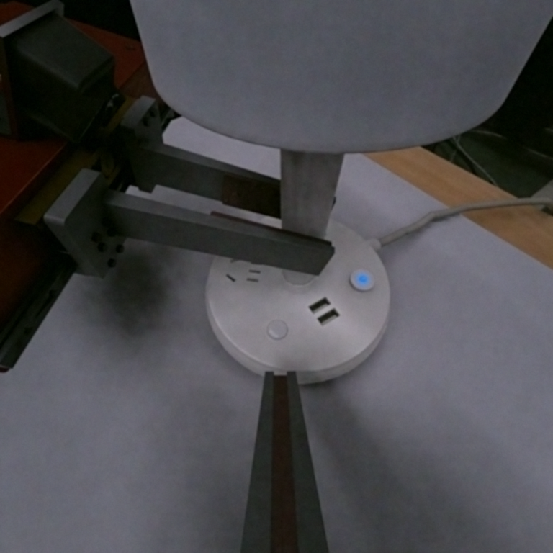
Input: Is the surface at <335, 412> to the gripper's left or to its right? Tell me briefly.
Output: Right.
Input: Is the surface at <47, 459> to the gripper's left or to its right? Tell me briefly.
Output: Left.
Input: Is the white lamp power cord to the gripper's left or to its right? Tell me briefly.
Output: Right.
